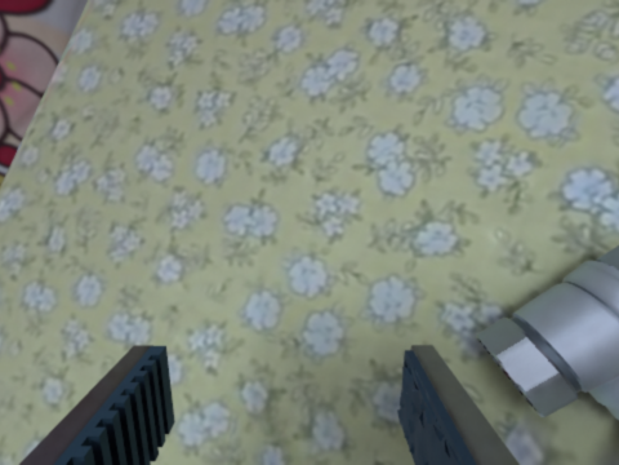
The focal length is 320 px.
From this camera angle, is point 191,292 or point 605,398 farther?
point 191,292

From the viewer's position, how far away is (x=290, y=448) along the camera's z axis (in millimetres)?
180

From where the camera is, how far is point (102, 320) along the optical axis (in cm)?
23.1

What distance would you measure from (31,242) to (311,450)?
275 millimetres

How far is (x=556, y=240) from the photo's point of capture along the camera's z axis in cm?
15.5

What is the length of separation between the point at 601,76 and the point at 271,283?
20.3 centimetres

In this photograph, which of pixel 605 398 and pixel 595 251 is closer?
pixel 605 398

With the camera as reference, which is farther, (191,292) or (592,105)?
(191,292)

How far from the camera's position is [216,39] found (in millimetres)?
232

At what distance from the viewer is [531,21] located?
17.0 cm

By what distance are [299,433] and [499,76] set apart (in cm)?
22.5

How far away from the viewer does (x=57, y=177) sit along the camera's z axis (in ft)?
0.87

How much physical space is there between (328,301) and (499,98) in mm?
144

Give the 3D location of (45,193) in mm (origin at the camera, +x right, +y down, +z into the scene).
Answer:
(-223, -33, 266)

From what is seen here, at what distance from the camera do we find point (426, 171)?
17.7 cm

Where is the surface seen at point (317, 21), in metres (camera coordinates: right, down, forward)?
(0.006, -0.139, 0.209)

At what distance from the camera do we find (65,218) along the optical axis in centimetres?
25.5
